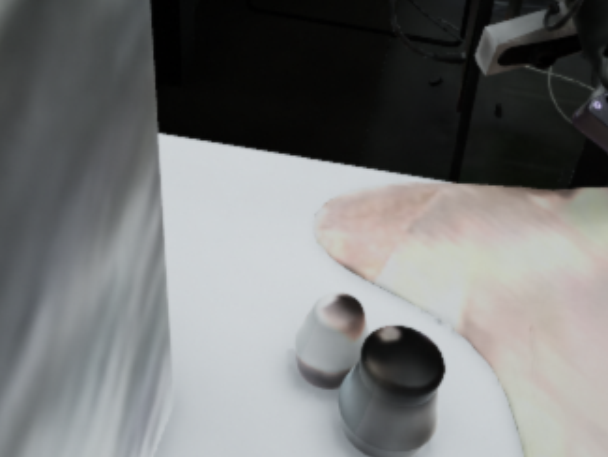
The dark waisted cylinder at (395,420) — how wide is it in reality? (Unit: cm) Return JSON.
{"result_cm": 5.6}
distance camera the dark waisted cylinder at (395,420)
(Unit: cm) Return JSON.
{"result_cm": 51.8}
